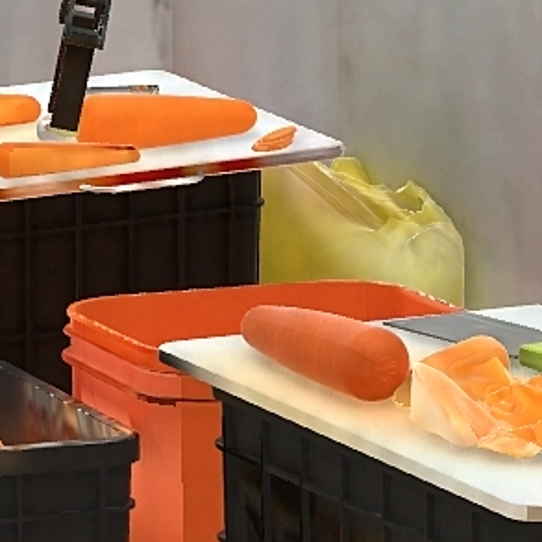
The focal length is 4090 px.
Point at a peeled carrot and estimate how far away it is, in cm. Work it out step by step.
Location: (370, 367)
Edge pixels: (313, 381), (335, 314)
Apparent size = √((335 - 313)² + (381 - 314)²) = 71 px
True size ≈ 5.1 cm
Depth = focal length × true size / apparent size = 4090 × 5.1 / 71 = 293.8 cm
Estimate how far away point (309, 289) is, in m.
3.545
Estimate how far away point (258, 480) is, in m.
3.045
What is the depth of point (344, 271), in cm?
379.2
